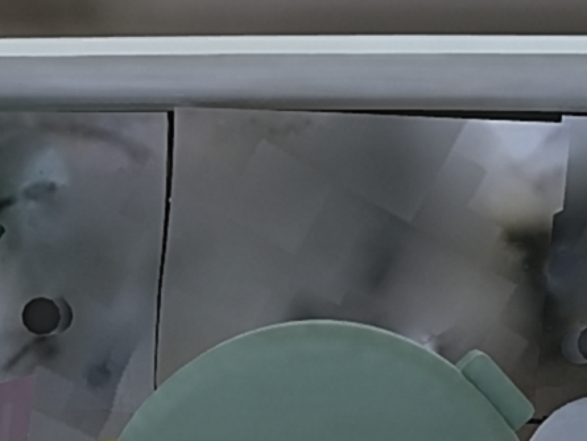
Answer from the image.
Let me know the depth of the surface at (524, 9). Give it in centimeters.
27.0 centimetres

the surface at (286, 295) vs the surface at (275, 409), which is further away
the surface at (286, 295)

What depth would a depth sensor at the camera report for the surface at (417, 110) in centimeters?
26.8 centimetres

what depth is the surface at (180, 205) at
Give it in centimeters.
23.7 centimetres

Would you say the surface at (406, 180) sits under 50 centimetres away from the camera? Write 1 for yes and 0 for no.
1

